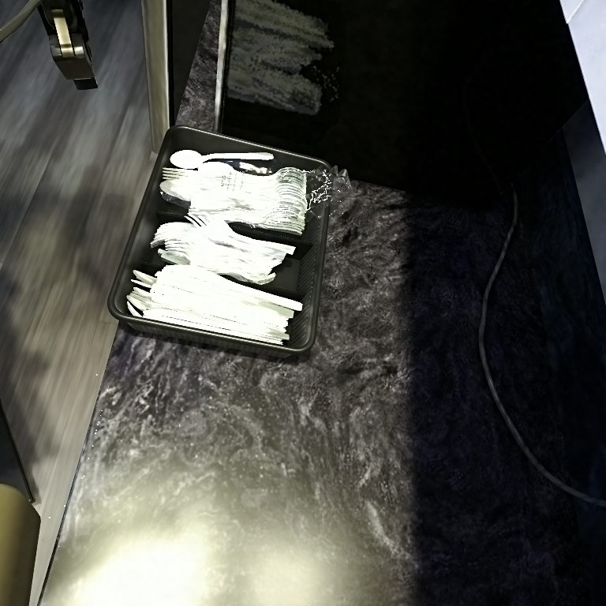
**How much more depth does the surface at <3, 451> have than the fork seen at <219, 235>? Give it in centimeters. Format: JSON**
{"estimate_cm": 49.0}

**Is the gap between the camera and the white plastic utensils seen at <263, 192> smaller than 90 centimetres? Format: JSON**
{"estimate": true}

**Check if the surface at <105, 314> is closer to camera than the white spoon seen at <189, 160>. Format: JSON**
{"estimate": false}

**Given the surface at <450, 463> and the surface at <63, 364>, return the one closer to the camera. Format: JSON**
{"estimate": "surface at <450, 463>"}

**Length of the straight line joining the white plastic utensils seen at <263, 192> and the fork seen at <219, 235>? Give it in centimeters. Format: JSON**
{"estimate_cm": 8.6}

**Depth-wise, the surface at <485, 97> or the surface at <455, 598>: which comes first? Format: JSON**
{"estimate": "surface at <455, 598>"}

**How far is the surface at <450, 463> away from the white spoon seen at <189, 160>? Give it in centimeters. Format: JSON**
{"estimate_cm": 53.9}

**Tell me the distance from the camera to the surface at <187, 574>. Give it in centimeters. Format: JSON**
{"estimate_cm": 50.2}

